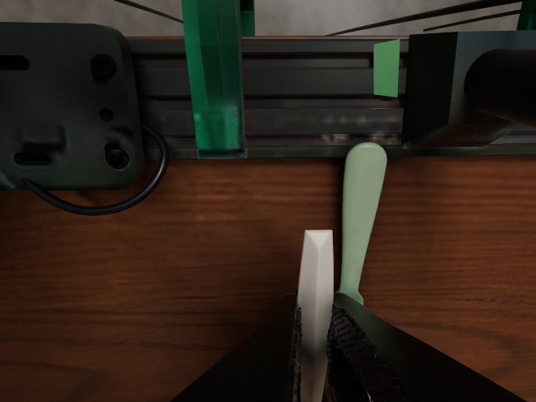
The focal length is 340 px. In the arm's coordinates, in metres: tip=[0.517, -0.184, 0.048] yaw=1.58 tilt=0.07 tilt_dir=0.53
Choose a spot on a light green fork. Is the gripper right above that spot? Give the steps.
Light green fork: pixel (369, 178)
Where the gripper would land: (296, 194)
Offset right in the image ≈ 0.037 m
Offset up in the image ≈ 0.021 m
Image right, in the arm's axes = (cos(yaw), sin(yaw)) = (cos(1.58), sin(1.58)) = (-0.009, 1.000)
Image up, in the arm's axes = (-sin(yaw), cos(yaw)) = (-1.000, -0.009)
Move = offset right · image right + offset up · image up = 0.037 · (-0.009, 1.000) + 0.021 · (-1.000, -0.009) = (-0.021, 0.037) m
Target = tip + move = (0.517, -0.184) + (-0.021, 0.037) = (0.496, -0.147) m
Distance to move = √((-0.021)² + 0.037²) = 0.043 m
Lined up (within 0.02 m)? 0.043 ≥ 0.02, so no
